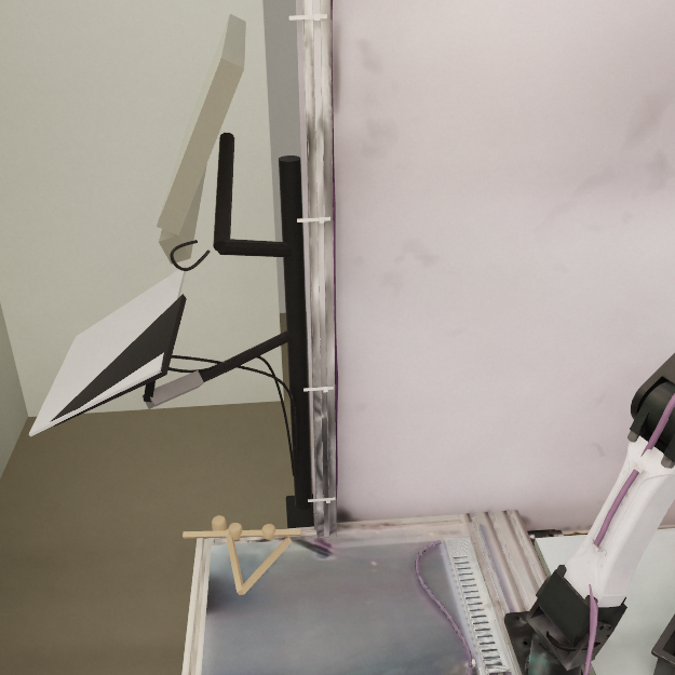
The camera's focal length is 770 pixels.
How far into the scene is the spot at (375, 129), counting from the camera?
=> 92.4 cm
Measure the straight-line distance from the spot at (396, 405) to the spot at (458, 399).
=> 9.0 cm
What's the depth to the spot at (637, 308)?
=> 107.2 cm
What's the range from the camera to the spot at (396, 405)?
=> 111.9 cm
Need depth of the spot at (520, 565) from the camera.
=> 113.0 cm
How far away does the spot at (511, 253) sit from the point where this was shot?
=> 101.7 cm
The spot at (397, 59) is it farther from camera than the spot at (458, 399)? Reply YES or NO.
=> NO
Taking depth into account, what's the distance between the spot at (520, 565) and the spot at (375, 129)?
=> 65.8 cm
